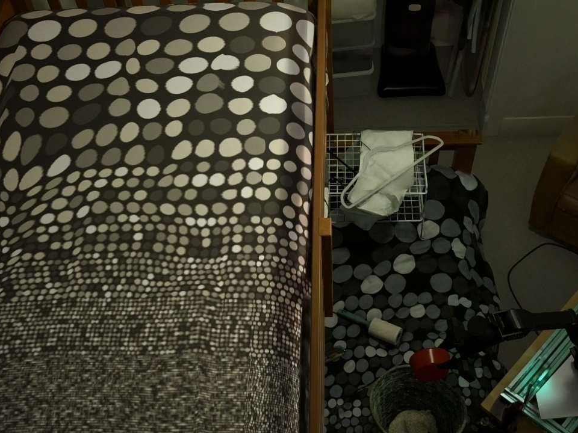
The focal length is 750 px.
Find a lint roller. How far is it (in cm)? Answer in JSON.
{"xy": [395, 335], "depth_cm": 252.8}
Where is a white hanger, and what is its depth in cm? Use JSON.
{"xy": [366, 162], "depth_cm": 255.7}
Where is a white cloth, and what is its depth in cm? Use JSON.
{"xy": [389, 198], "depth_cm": 251.9}
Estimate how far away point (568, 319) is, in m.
2.069
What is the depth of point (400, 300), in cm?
265.6
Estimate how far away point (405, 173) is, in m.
2.533
